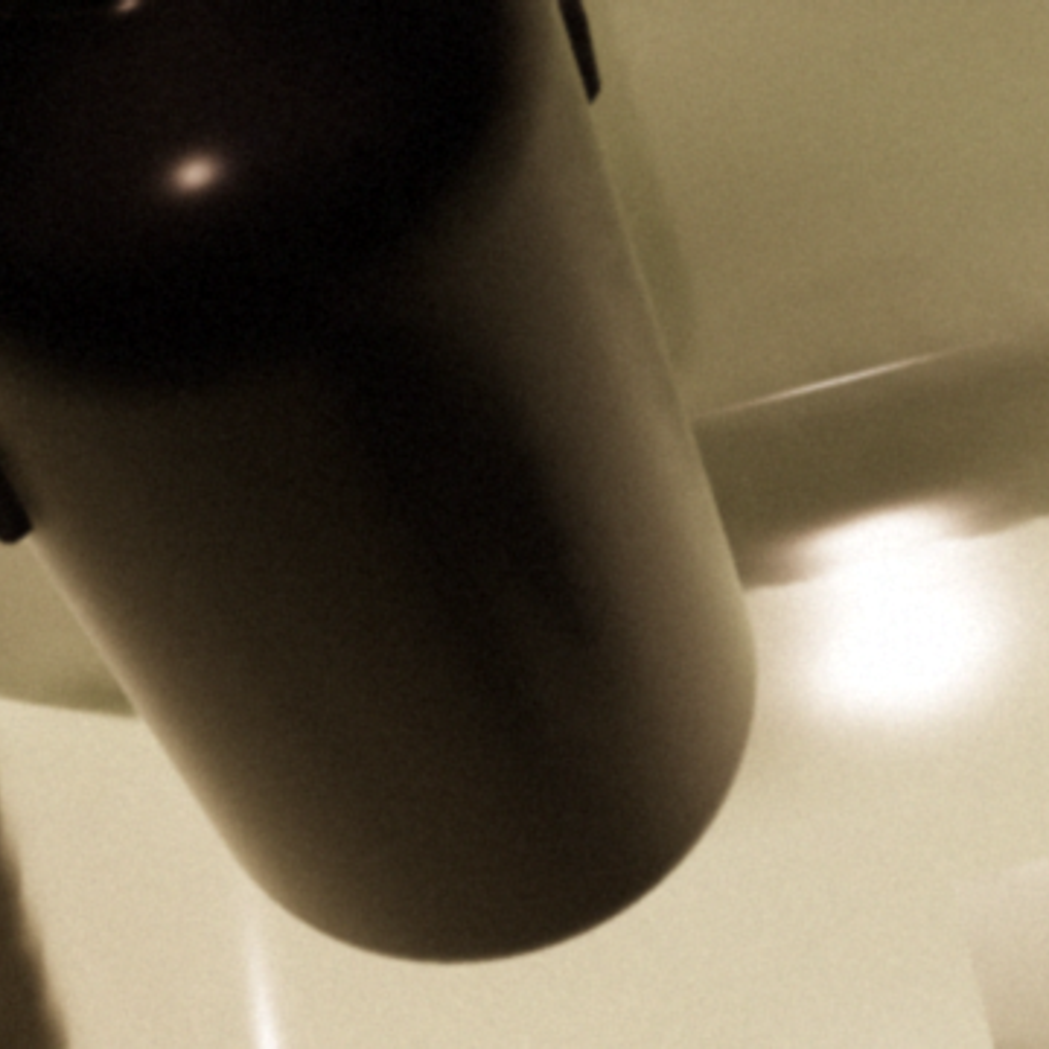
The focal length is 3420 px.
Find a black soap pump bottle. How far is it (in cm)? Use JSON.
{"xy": [237, 397], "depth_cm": 25.4}
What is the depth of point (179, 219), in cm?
24.4
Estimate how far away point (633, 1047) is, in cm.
64.0
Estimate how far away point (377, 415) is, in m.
0.262
